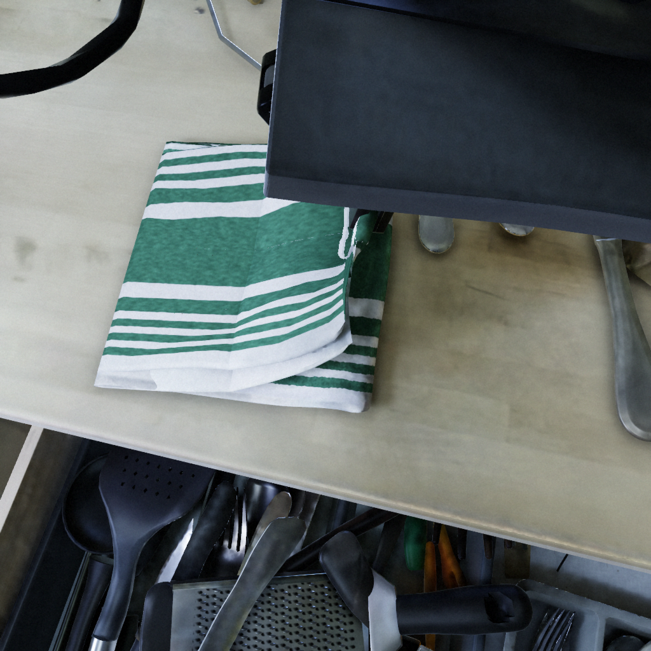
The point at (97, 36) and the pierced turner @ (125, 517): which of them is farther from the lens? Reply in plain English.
The pierced turner @ (125, 517) is deeper.

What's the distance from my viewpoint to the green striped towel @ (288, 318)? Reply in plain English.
The depth is 295 millimetres.

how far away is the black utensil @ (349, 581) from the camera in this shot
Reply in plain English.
It's 400 millimetres away.

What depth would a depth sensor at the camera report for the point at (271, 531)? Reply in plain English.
The depth is 376 millimetres.

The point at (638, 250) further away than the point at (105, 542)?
No

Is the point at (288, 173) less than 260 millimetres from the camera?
Yes

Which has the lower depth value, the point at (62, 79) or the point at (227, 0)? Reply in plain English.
Pretty sure it's the point at (62, 79).

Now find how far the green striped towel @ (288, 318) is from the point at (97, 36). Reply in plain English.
I get 174 millimetres.

